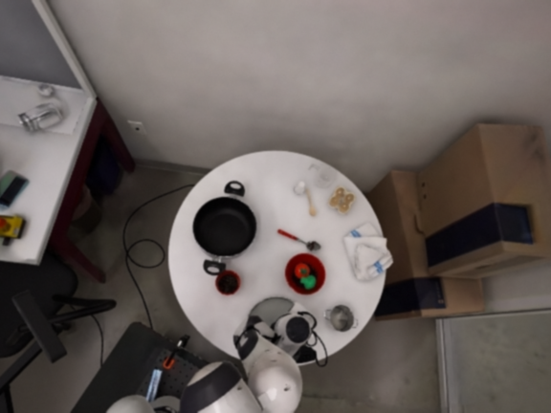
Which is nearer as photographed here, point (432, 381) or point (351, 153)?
point (351, 153)

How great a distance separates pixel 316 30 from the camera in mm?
1160

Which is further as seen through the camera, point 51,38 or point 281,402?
point 51,38

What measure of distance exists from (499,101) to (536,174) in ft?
1.06

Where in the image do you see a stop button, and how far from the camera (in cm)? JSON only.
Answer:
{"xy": [5, 227], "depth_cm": 126.7}

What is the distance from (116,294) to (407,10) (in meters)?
1.96

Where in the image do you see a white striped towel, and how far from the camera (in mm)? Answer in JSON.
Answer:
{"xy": [363, 253], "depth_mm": 1434}

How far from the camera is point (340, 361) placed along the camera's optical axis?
2.01 m

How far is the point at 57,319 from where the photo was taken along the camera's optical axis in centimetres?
129.8

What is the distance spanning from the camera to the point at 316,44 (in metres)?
1.22

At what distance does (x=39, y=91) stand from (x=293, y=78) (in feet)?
3.61

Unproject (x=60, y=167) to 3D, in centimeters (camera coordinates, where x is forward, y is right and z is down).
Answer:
(143.7, -88.5, -15.9)

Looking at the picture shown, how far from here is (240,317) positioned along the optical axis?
131.4 centimetres

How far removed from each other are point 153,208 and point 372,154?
1374 mm

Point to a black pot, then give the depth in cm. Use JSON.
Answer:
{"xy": [223, 217], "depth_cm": 144.1}

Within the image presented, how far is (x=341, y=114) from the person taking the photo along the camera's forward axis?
1563 millimetres

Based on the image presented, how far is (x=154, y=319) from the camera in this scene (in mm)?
1969

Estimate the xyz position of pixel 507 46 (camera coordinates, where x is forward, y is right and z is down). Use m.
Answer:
(1.134, 0.775, -0.535)

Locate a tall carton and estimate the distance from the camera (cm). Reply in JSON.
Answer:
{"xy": [497, 177], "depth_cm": 131.4}

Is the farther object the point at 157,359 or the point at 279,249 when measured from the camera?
the point at 279,249

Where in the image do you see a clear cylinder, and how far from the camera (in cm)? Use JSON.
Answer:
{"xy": [45, 115], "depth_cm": 143.2}

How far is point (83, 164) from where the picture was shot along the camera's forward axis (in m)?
1.57
